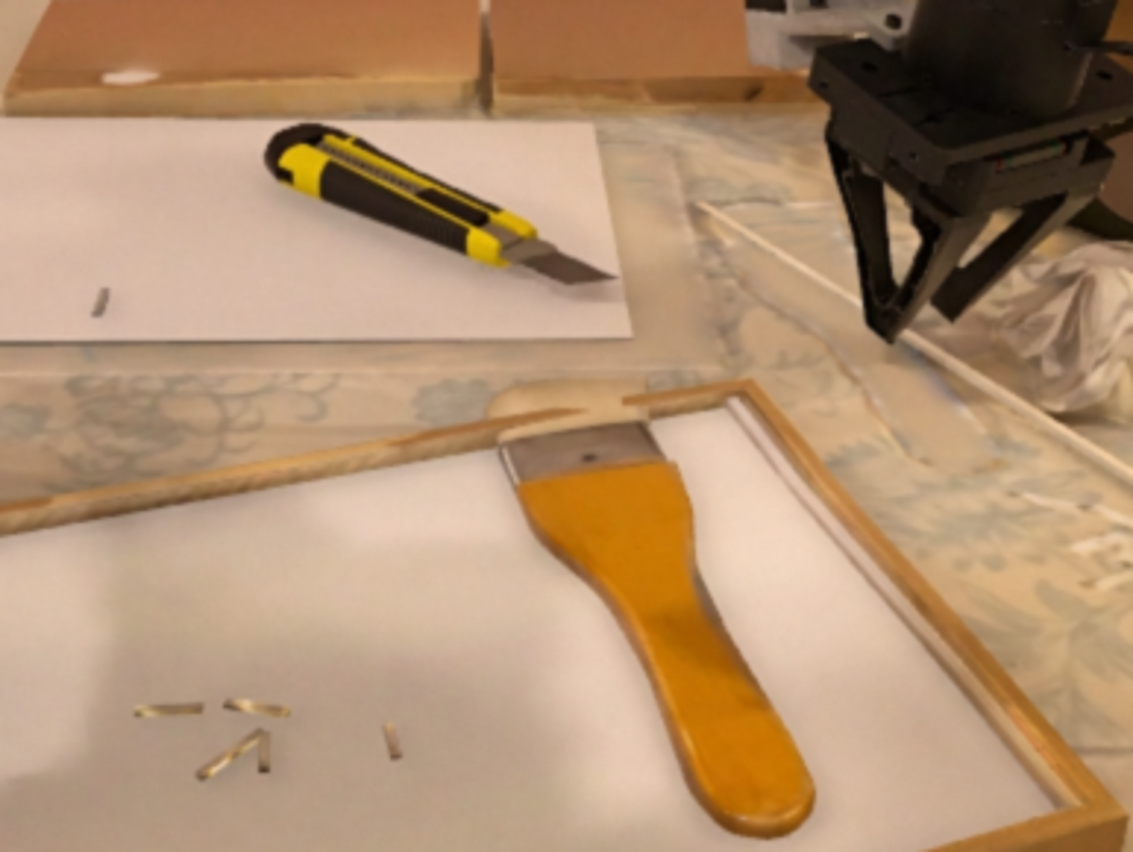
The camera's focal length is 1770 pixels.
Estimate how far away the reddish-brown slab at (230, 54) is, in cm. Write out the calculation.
Actual span ~ 21.2 cm
Endpoints: (21, 59), (481, 50)
Apparent span = sqrt((481 - 21)**2 + (59 - 50)**2) = 460 px
Distance = focal length * actual span / apparent span = 1770 * 21.2 / 460 = 81.6 cm
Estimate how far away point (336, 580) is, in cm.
49.1
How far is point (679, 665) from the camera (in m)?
0.46
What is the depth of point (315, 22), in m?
0.88
